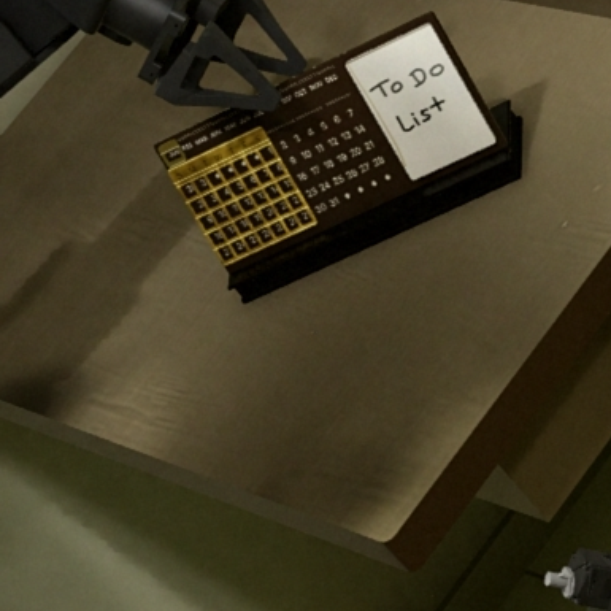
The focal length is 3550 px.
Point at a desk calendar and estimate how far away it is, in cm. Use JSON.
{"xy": [402, 143], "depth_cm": 266.3}
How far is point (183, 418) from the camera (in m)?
2.674
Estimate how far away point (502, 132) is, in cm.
265.2
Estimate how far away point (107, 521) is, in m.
3.244
